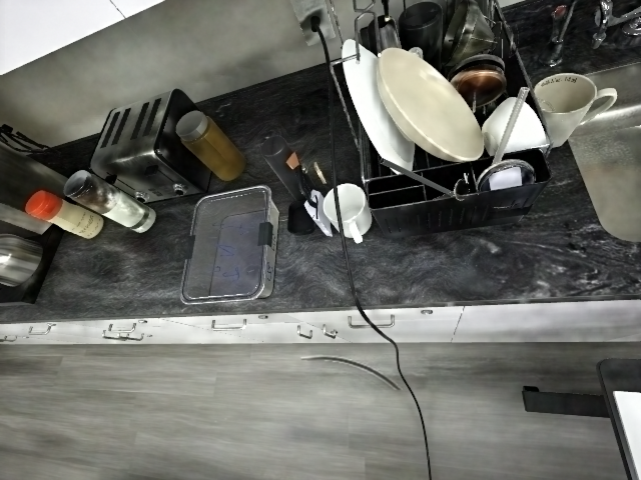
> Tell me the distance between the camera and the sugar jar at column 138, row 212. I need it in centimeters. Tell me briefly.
85.8 centimetres or so.
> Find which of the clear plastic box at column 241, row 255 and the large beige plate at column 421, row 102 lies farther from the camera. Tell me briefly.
That would be the clear plastic box.
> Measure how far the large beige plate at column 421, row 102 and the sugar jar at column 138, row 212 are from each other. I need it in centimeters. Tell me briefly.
78.3 centimetres
